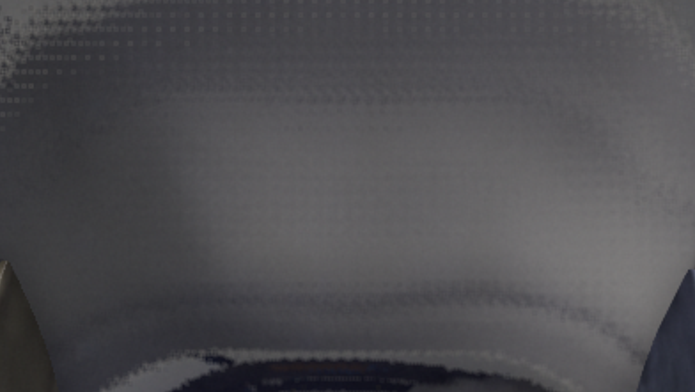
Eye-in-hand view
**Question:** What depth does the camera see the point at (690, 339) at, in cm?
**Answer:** 8.1 cm

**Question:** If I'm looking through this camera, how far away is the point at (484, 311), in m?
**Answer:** 0.103 m

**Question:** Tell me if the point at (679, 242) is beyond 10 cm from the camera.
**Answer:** no

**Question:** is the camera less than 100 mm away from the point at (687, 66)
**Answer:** yes

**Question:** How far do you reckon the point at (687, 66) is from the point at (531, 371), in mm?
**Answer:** 46 mm

